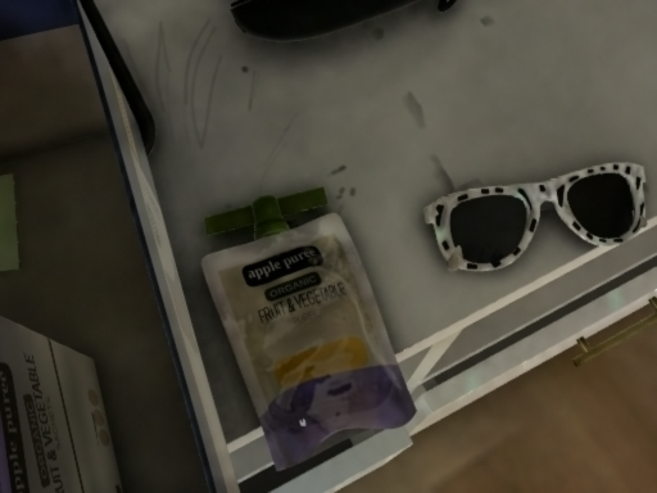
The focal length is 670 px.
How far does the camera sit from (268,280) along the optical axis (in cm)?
33.4

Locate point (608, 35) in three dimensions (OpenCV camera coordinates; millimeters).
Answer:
(172, -130, 412)

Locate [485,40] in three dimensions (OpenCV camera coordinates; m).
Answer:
(0.096, -0.125, 0.409)

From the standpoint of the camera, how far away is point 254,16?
1.193 ft

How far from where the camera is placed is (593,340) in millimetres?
945

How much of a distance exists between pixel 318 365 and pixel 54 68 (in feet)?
0.588

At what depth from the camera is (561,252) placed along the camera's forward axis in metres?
0.359

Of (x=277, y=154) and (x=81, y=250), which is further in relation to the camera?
(x=277, y=154)

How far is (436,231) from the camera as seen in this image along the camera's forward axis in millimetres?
351

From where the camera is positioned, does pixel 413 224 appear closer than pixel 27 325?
No

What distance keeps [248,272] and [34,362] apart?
4.79 inches

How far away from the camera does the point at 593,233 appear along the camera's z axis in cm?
35.4

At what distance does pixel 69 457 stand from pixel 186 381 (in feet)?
0.225

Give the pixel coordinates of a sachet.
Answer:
(291, 325)

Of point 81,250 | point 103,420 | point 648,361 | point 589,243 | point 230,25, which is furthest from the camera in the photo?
point 648,361

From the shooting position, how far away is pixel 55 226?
13.44 inches

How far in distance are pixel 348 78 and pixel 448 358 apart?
0.248 m

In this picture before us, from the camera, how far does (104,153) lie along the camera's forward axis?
0.355 metres
